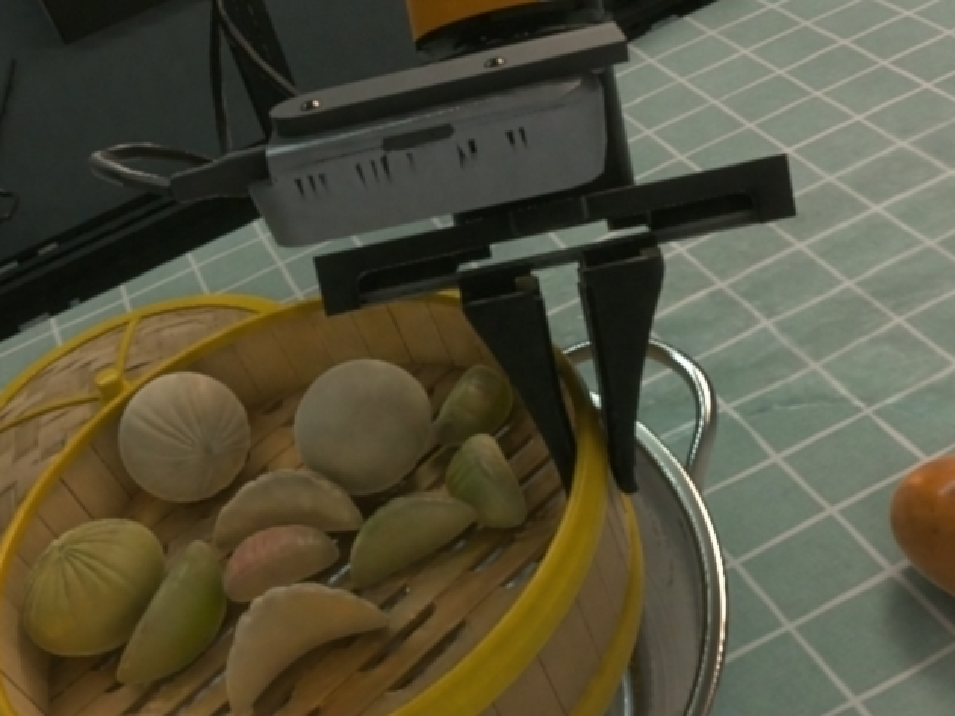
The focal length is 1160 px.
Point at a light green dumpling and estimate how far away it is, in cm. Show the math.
Position in the image: (488, 482)
Edge pixels: (461, 446), (501, 526)
Size in pixels = √((501 − 461)² + (526 − 446)²) = 89 px
Actual size ≈ 3.2 cm
Depth = focal length × actual size / size in pixels = 1160 × 3.2 / 89 = 41.7 cm
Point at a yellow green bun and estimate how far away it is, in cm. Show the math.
Position in the image: (91, 559)
Edge pixels: (53, 652), (128, 520)
Size in pixels = √((128 − 53)² + (652 − 520)²) = 152 px
Actual size ≈ 5.2 cm
Depth = focal length × actual size / size in pixels = 1160 × 5.2 / 152 = 39.7 cm
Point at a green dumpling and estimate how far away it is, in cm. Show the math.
Position in the image: (424, 519)
Edge pixels: (349, 558), (460, 500)
Size in pixels = √((460 − 349)² + (558 − 500)²) = 125 px
Actual size ≈ 4.2 cm
Depth = focal length × actual size / size in pixels = 1160 × 4.2 / 125 = 39.0 cm
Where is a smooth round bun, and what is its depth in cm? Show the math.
Position in the image: (373, 439)
Edge pixels: (307, 390), (419, 458)
Size in pixels = √((419 − 307)² + (458 − 390)²) = 131 px
Actual size ≈ 4.7 cm
Depth = focal length × actual size / size in pixels = 1160 × 4.7 / 131 = 41.6 cm
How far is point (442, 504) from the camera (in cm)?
38.3
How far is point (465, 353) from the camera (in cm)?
45.4
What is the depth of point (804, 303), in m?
0.57
